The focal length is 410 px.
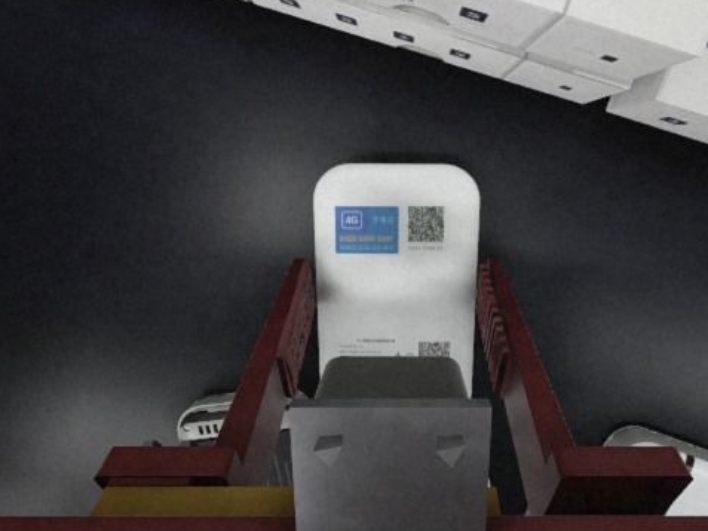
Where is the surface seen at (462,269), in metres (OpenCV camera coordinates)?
(0.042, 0.001, 0.155)

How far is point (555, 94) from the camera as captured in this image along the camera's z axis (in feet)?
0.51

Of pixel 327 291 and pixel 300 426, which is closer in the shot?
pixel 300 426

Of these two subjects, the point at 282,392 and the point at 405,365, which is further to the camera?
the point at 282,392

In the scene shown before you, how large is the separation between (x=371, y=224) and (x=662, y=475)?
4.31 inches

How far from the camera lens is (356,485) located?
2.35 inches

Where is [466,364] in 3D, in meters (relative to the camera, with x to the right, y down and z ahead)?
(0.046, 0.040, 0.166)

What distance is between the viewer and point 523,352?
11.4 centimetres

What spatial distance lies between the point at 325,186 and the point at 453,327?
7.3 centimetres

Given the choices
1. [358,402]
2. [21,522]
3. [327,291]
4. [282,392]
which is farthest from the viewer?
[327,291]

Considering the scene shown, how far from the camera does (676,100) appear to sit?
124 millimetres

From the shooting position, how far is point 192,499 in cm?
8.8

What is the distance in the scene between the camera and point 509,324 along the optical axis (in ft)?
0.40

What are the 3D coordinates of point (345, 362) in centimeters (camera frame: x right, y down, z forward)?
(-0.1, 1.6, 7.2)

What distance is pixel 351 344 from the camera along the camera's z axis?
0.552ft

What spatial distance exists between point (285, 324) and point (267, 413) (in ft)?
0.09

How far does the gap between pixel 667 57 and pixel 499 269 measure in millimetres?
78

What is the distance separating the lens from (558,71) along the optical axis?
0.13 m

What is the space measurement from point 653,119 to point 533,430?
0.13 meters

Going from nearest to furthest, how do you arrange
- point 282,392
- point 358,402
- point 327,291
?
point 358,402
point 282,392
point 327,291

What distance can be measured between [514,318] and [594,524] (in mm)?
61

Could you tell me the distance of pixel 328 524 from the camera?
6.2 cm

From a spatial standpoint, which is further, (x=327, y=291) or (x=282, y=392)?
(x=327, y=291)
